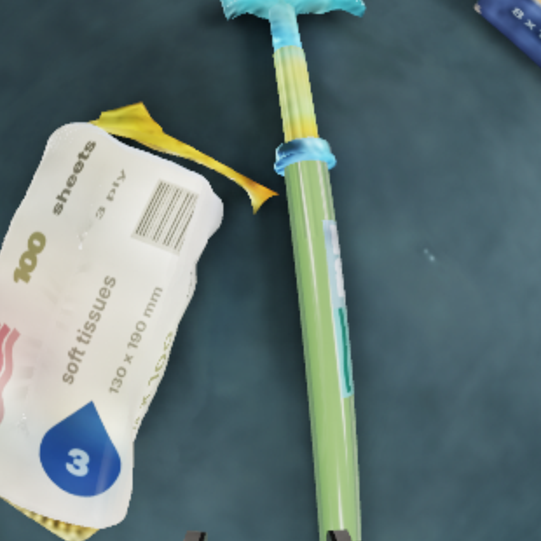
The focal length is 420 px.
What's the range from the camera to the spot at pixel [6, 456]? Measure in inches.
Its depth is about 5.8 in.
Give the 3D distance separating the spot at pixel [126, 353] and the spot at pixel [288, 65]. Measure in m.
Around 0.162 m.
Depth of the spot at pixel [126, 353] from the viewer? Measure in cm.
It's about 16.0 cm away.
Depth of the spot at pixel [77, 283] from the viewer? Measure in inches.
Looks like 6.3 in.
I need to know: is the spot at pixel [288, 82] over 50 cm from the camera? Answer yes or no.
no
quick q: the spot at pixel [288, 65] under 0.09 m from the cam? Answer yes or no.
no
